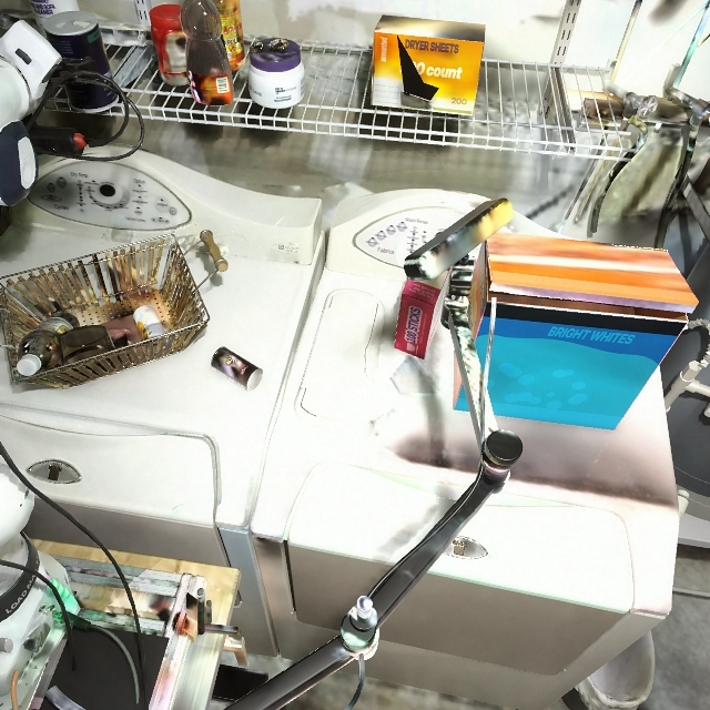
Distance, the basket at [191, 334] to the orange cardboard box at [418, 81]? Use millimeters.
589

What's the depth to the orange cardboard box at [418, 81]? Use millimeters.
1088

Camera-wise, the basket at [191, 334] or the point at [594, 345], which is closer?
point at [594, 345]

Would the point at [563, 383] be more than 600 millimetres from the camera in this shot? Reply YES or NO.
YES

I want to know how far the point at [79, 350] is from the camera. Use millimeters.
1029

